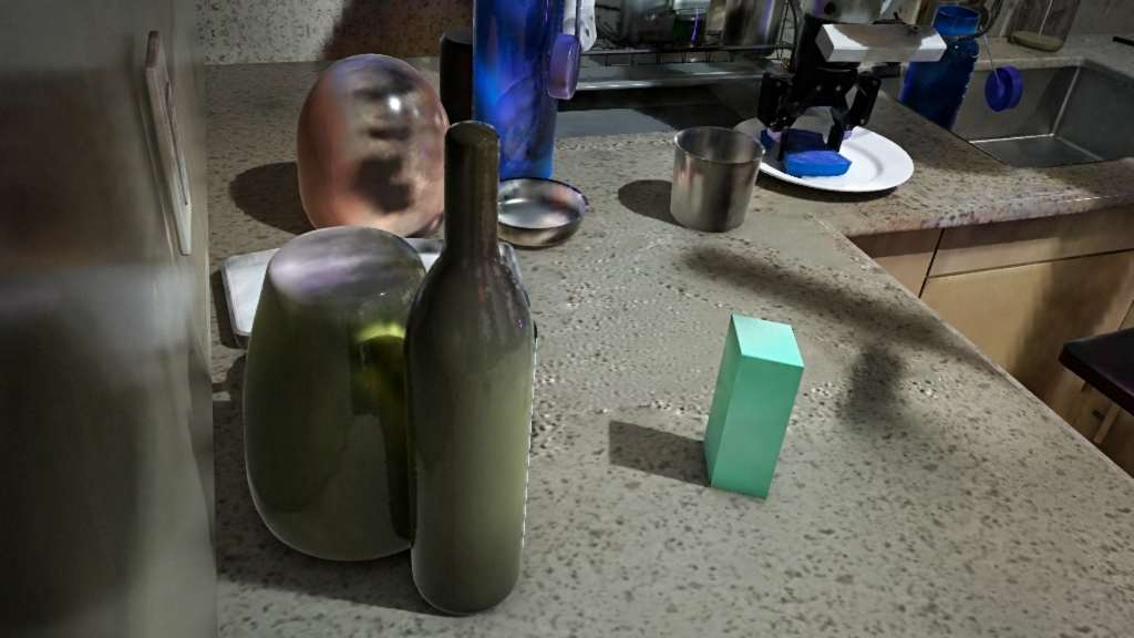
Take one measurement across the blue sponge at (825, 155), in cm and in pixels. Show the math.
Actual span ≈ 7.7 cm
Edge pixels: (785, 149), (849, 159)
Apparent span = √((849 - 785)² + (159 - 149)²) = 65 px
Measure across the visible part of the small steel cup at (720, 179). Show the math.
Actual span ≈ 8.4 cm
Edge pixels: (672, 177), (754, 182)
Apparent span = √((754 - 672)² + (182 - 177)²) = 82 px
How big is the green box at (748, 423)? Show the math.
Actual span ≈ 12.2 cm
Edge pixels: (734, 492), (771, 322)
Apparent span = √((771 - 734)² + (492 - 322)²) = 174 px
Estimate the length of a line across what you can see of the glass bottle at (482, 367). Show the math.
Actual span ≈ 6.3 cm
Edge pixels: (404, 367), (534, 367)
Apparent span = 534 - 404 = 130 px
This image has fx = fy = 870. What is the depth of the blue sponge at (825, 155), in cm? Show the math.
Depth = focal length · actual span / apparent span = 870 · 7.7 / 65 = 103.1 cm
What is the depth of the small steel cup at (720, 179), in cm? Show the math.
Depth = focal length · actual span / apparent span = 870 · 8.4 / 82 = 89.1 cm
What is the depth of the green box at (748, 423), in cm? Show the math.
Depth = focal length · actual span / apparent span = 870 · 12.2 / 174 = 61.0 cm
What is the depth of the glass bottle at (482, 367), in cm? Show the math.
Depth = focal length · actual span / apparent span = 870 · 6.3 / 130 = 42.2 cm
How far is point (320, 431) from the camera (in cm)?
47.0
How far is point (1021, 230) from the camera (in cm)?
109.1
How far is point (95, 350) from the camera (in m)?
0.28
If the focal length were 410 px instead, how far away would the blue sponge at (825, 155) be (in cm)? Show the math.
Depth = focal length · actual span / apparent span = 410 · 7.7 / 65 = 48.6 cm
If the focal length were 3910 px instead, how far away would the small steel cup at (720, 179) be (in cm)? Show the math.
Depth = focal length · actual span / apparent span = 3910 · 8.4 / 82 = 400.5 cm
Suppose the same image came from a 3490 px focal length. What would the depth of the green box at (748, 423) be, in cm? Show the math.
Depth = focal length · actual span / apparent span = 3490 · 12.2 / 174 = 244.7 cm
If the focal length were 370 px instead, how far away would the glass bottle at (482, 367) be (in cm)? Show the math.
Depth = focal length · actual span / apparent span = 370 · 6.3 / 130 = 17.9 cm
